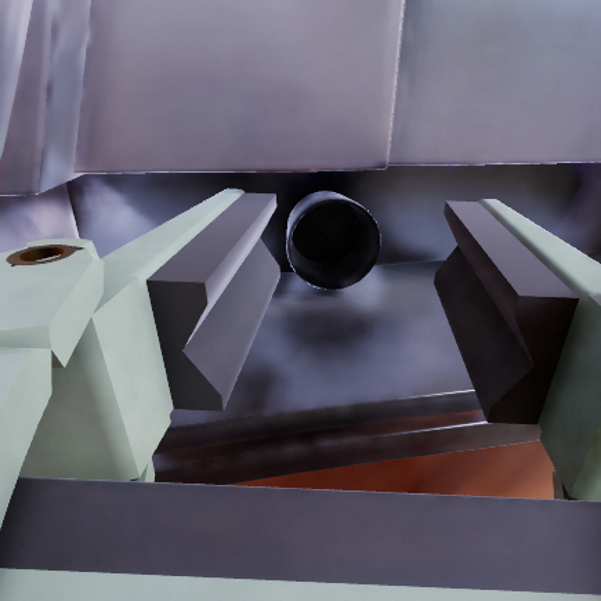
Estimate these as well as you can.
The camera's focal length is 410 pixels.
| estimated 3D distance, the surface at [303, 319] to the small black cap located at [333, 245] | 4 centimetres. |
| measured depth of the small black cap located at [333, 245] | 14 centimetres. |
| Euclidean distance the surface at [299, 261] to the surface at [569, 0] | 9 centimetres. |
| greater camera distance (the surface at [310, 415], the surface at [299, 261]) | The surface at [299, 261]. |
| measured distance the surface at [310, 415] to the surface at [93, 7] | 8 centimetres. |
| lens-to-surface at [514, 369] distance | 6 centimetres. |
